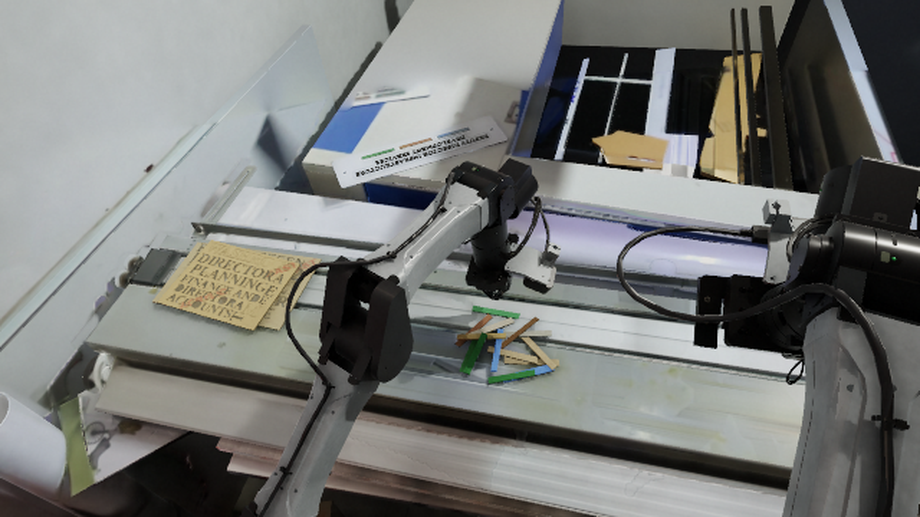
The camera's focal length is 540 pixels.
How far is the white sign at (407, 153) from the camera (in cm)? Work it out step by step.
Physical size ≈ 42.8 cm
Opposite edges: (336, 175), (499, 127)
Apparent size = √((499 - 336)² + (175 - 127)²) = 170 px
Distance = focal length · physical size / apparent size = 540 · 42.8 / 170 = 136.0 cm
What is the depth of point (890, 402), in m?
0.28
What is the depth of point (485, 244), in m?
0.78
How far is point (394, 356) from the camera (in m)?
0.61
